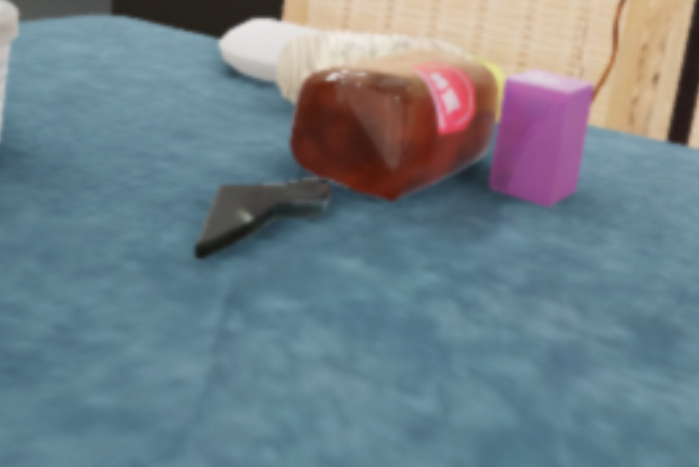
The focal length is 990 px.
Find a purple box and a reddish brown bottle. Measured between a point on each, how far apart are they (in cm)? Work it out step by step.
Purple box: pixel (556, 131), depth: about 42.4 cm
Reddish brown bottle: pixel (361, 110), depth: about 41.9 cm
Difference in the image plane: about 8.4 cm
Depth difference = 42.4 - 41.9 = 0.5 cm
Distance = sqrt(difference in the image plane^2 + depth difference^2) = sqrt(8.4^2 + 0.5^2) = 8.4 cm
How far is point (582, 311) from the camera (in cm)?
33.2
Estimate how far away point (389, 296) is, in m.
0.33
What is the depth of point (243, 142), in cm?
47.7
